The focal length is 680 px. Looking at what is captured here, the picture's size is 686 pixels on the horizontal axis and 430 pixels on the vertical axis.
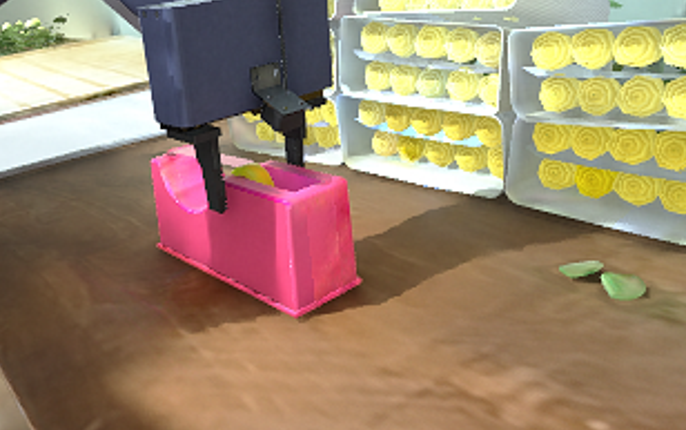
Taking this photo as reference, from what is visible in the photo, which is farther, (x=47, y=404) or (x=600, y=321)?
(x=600, y=321)

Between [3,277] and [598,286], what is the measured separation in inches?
19.73

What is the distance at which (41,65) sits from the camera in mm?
1841

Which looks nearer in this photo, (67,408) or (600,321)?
(67,408)

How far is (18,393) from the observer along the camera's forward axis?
17.02 inches

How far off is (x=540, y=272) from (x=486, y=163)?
21.3 centimetres

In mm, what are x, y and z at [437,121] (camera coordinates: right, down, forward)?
(96, -100, 736)

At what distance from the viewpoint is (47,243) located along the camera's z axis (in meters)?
0.664

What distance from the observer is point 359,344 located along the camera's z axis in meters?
0.474

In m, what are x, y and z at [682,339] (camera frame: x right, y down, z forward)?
(0.206, 0.076, 0.468)

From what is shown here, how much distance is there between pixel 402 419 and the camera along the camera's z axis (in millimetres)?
402

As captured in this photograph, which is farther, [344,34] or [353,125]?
[353,125]

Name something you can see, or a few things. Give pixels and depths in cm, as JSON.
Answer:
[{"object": "pink tape dispenser", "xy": [283, 255], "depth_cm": 49.4}]

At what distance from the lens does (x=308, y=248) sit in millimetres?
497

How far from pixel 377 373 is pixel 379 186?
341mm

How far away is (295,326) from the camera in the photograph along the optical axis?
49.8cm

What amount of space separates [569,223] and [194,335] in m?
0.346

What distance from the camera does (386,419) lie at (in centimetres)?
40.3
